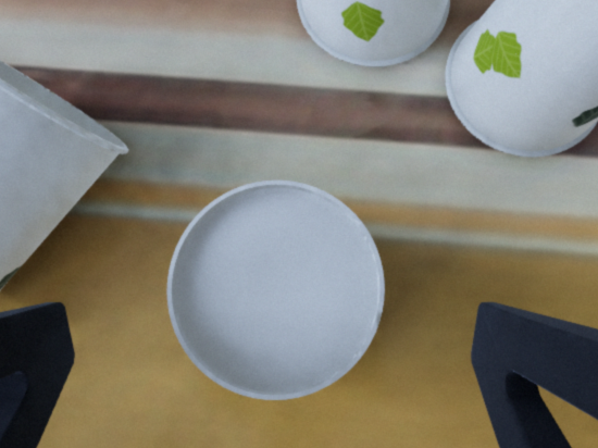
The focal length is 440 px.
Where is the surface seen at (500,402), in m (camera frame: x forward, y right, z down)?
(0.078, 0.036, 0.032)

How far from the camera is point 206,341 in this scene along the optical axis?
0.106 m

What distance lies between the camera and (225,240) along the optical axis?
0.110 m

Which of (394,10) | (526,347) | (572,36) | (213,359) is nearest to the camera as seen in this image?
(526,347)

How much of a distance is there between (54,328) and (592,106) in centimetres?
18.1

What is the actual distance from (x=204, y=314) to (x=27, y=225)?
91 mm

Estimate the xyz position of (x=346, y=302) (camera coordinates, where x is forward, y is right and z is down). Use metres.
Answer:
(0.107, 0.012, 0.019)

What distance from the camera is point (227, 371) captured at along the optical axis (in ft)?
0.343

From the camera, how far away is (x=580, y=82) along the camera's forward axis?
0.146m

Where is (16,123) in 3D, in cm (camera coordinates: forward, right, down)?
(13.7, -8.8, -3.1)

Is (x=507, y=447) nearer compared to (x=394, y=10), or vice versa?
(x=507, y=447)

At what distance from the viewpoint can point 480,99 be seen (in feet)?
0.598

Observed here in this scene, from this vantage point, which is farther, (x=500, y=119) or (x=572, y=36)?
(x=500, y=119)

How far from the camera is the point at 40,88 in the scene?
0.193 metres

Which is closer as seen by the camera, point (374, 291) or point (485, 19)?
point (374, 291)

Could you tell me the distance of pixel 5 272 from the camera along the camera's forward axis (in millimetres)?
165

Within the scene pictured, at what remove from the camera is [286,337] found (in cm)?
10.6

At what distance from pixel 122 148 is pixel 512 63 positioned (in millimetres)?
149

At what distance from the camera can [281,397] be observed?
9.9 cm

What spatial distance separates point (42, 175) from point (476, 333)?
0.142 meters

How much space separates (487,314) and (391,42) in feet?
0.472

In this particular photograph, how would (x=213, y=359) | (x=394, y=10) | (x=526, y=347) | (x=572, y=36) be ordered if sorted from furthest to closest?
1. (x=394, y=10)
2. (x=572, y=36)
3. (x=213, y=359)
4. (x=526, y=347)
